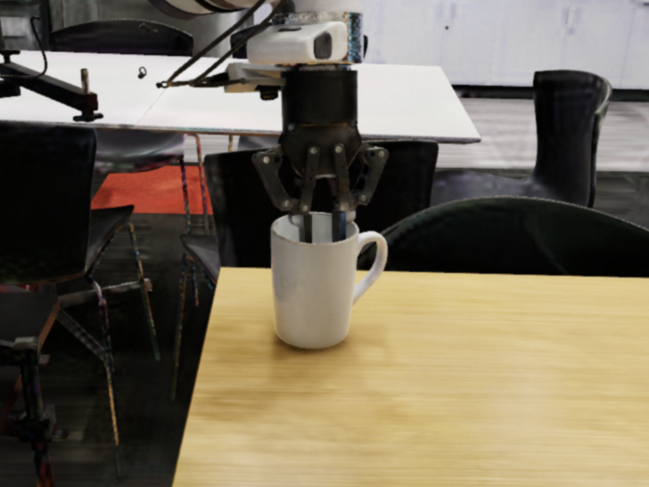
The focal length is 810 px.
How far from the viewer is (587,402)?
2.539ft

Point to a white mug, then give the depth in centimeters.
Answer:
(317, 282), 80.4 centimeters

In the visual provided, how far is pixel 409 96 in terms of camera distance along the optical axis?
6.933ft

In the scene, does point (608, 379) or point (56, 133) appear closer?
point (608, 379)

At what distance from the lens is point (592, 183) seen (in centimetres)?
193.2

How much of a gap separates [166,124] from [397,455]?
49.75 inches

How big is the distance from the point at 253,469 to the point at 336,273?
0.222 m

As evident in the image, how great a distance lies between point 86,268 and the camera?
170.8 cm

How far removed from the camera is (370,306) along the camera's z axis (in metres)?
0.940

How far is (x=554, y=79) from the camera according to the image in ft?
7.284

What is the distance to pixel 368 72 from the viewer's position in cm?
236.5

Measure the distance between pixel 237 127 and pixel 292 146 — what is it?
103.9cm

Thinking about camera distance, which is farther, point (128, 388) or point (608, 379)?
point (128, 388)

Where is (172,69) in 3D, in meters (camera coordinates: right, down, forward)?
(-0.436, -0.500, 2.315)

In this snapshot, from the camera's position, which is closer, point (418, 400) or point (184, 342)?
point (418, 400)

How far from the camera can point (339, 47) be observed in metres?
0.736

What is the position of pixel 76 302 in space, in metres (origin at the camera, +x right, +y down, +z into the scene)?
(-0.755, 0.180, 2.454)

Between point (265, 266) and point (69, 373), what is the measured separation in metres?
0.950

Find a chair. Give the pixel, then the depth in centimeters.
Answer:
(26, 179), 157.3 centimeters
